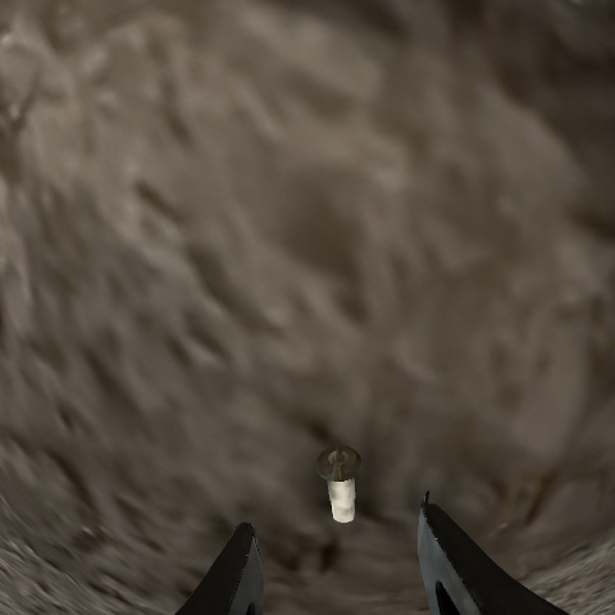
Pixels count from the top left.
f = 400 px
offset from gripper axis to the surface at (356, 3)	right 0.3 centimeters and up 11.4 centimeters
fingertips → the surface at (48, 27)	13.5 centimeters
fingertip offset to the surface at (561, 244)	right 4.8 centimeters, up 7.0 centimeters and forward 0.9 centimeters
the surface at (356, 3) along-axis offset from the gripper tips	0.7 centimeters
